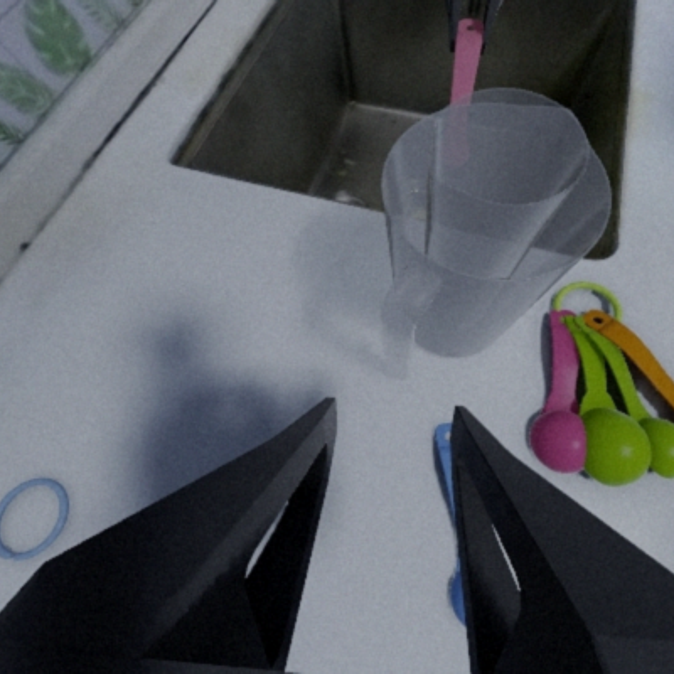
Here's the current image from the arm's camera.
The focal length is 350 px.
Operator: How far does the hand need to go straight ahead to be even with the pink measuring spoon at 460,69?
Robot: ~208 millimetres.
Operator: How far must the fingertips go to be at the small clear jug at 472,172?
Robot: ~128 millimetres.
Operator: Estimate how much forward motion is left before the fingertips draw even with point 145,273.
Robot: ~162 millimetres.
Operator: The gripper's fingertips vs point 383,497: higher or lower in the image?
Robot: Higher.
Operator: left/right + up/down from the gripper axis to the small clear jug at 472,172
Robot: 33 millimetres to the right and 66 millimetres up.
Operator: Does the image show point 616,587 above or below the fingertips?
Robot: Below.
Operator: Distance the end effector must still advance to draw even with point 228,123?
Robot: ~318 millimetres.
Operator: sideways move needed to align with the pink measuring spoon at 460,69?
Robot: 34 millimetres to the right.
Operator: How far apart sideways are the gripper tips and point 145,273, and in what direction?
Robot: 202 millimetres to the left.
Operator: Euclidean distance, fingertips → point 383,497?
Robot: ~123 millimetres.
